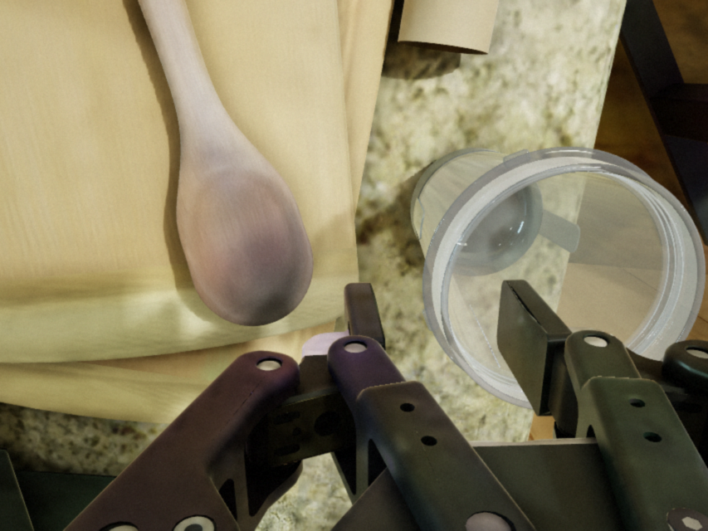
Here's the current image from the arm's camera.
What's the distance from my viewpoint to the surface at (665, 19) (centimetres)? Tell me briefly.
Close to 116 cm.
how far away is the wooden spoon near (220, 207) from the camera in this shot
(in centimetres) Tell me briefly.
Roughly 32 cm.
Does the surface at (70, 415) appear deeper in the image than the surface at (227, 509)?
Yes
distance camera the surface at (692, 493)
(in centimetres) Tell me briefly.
The surface at (692, 493) sits about 8 cm away.
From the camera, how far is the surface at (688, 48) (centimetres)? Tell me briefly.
That's 118 cm.
